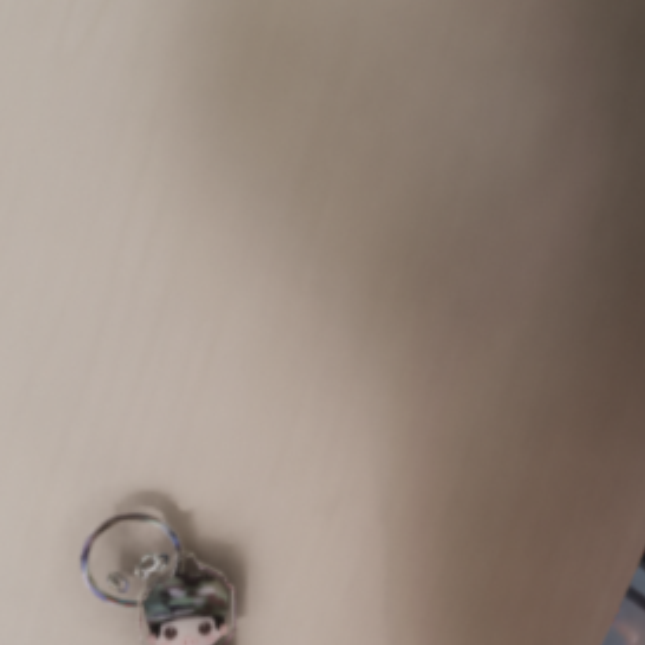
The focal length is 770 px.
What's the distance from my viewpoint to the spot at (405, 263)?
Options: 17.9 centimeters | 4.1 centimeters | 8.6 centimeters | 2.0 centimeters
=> 17.9 centimeters
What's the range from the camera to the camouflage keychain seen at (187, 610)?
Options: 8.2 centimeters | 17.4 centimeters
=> 17.4 centimeters
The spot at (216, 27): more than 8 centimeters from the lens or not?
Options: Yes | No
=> Yes
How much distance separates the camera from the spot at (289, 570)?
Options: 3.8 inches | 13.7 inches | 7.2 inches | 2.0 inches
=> 7.2 inches
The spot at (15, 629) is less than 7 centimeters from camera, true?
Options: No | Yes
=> No
